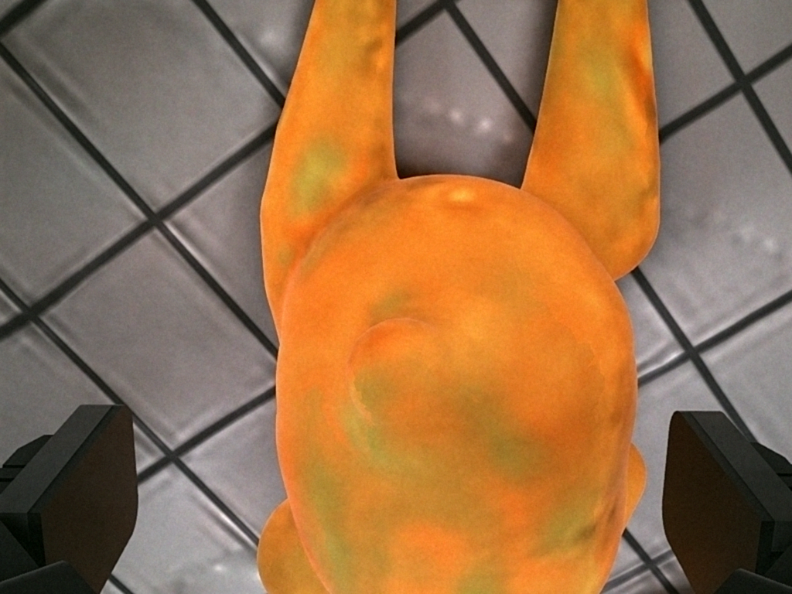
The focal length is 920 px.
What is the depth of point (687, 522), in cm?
13.5
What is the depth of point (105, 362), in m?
0.213
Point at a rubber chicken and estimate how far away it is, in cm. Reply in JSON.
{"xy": [433, 400], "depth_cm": 13.1}
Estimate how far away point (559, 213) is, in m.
0.165
